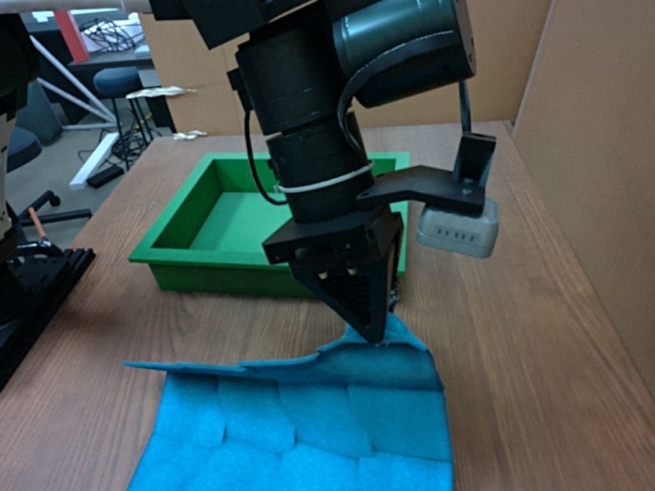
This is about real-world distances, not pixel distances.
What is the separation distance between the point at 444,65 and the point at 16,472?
552 mm

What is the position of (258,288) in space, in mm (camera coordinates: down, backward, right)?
(58, -597, -95)

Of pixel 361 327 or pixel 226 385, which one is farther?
pixel 226 385

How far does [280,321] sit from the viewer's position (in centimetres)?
57.1

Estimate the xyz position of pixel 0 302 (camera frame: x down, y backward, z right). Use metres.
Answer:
(0.070, -0.534, -0.402)

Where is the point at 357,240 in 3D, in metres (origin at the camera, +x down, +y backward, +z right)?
(-0.003, -0.229, 0.016)

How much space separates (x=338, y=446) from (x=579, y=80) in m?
0.586

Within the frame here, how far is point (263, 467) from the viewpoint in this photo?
0.421 meters

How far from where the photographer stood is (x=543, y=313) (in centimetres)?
54.0

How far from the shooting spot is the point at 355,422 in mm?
394

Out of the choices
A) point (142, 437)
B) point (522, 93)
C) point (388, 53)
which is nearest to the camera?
point (388, 53)

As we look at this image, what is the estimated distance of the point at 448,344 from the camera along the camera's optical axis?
0.518m

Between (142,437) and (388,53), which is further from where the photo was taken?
(142,437)

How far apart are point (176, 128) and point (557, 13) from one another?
2.598 ft

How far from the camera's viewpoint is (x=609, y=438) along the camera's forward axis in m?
0.420

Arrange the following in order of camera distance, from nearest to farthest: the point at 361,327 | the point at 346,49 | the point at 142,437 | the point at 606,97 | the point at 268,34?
the point at 346,49
the point at 268,34
the point at 361,327
the point at 142,437
the point at 606,97

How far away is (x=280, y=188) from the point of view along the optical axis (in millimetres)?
269

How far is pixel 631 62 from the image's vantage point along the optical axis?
491mm

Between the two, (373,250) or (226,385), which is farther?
(226,385)

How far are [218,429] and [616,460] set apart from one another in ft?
1.259

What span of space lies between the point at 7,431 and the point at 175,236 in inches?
12.09

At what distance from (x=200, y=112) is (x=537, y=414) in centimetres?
87.1

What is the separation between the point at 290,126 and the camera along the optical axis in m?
0.239
